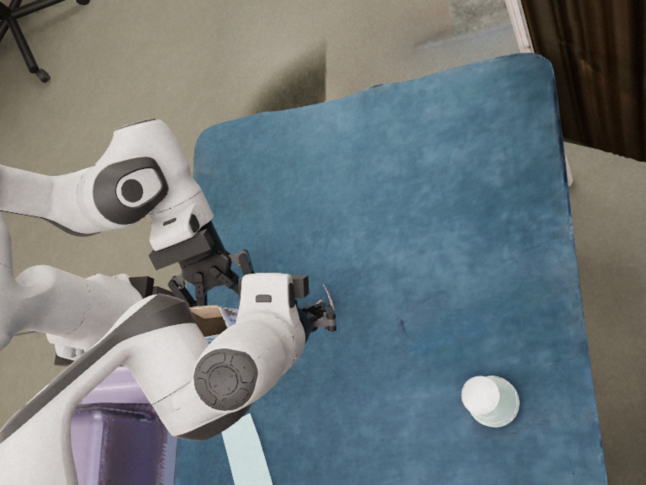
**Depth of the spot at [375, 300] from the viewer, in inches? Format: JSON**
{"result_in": 45.4}

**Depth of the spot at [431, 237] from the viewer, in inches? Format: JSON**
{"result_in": 45.0}

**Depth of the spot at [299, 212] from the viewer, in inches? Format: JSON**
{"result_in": 49.8}

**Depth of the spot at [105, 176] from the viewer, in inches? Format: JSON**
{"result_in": 37.1}

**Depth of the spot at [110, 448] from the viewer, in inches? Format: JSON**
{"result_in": 50.6}

